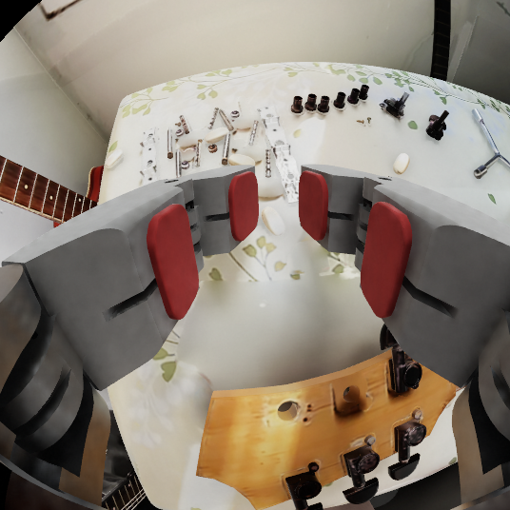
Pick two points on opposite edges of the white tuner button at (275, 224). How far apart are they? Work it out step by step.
Physical size ≈ 2.1 cm
Edges: (265, 208), (281, 234)
Apparent size = √((281 − 265)² + (234 − 208)²) = 31 px
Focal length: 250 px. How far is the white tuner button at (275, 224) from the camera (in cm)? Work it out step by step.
Depth = focal length × physical size / apparent size = 250 × 2.1 / 31 = 16.9 cm
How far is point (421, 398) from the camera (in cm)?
12.3
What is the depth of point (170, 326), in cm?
6.5
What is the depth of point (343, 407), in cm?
11.6
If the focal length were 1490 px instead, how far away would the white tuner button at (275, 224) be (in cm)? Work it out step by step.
Depth = focal length × physical size / apparent size = 1490 × 2.1 / 31 = 100.9 cm
